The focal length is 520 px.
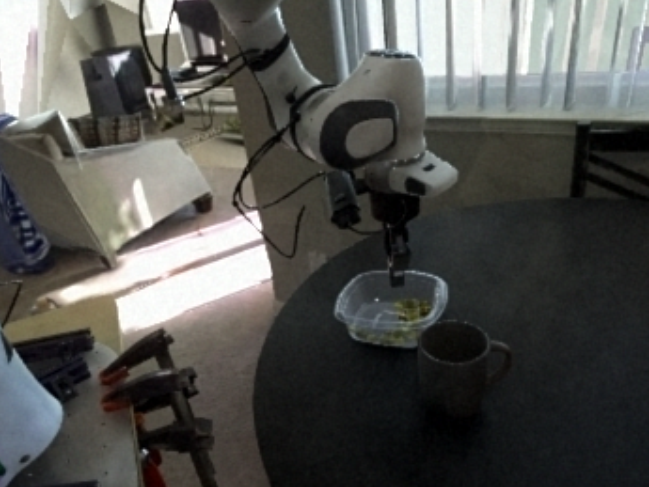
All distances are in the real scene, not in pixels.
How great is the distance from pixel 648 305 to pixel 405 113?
1.690 ft

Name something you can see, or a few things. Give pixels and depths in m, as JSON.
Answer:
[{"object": "clear plastic container", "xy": [369, 307], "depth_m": 0.932}, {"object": "gray mug", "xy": [441, 354], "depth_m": 0.720}, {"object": "chair", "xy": [636, 140], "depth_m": 1.244}]

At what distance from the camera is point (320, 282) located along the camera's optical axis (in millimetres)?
1025

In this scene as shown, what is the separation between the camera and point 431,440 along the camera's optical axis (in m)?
0.654

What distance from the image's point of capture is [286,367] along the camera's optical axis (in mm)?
809

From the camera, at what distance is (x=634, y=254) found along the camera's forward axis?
99.6cm

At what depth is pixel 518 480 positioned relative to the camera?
59.3 centimetres

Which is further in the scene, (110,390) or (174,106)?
(110,390)

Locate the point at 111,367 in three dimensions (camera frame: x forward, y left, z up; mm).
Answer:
(666, 283, -169)

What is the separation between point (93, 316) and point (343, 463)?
0.477 meters

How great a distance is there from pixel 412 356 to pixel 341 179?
0.954 feet

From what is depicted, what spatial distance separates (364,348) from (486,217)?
1.707 ft

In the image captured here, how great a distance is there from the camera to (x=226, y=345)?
6.867 ft

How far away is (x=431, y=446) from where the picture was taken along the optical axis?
0.646 meters

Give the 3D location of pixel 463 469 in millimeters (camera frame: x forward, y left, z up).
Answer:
(613, -165, -274)

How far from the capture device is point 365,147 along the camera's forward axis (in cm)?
67.0
